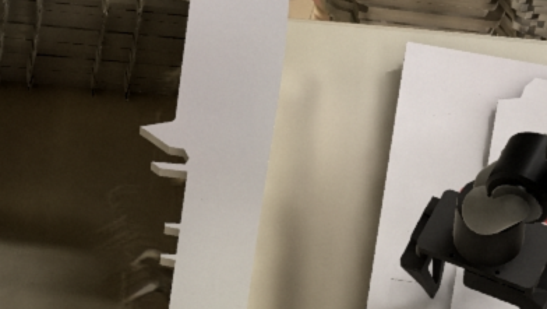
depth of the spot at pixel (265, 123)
9.4ft
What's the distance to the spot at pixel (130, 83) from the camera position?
10.2ft
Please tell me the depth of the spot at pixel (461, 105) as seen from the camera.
10.2ft
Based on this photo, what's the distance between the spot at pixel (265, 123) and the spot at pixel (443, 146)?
0.9ft
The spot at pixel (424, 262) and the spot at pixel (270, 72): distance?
0.7ft
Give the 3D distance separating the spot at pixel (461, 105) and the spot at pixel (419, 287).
0.6ft
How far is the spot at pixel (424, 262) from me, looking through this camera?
9.5ft
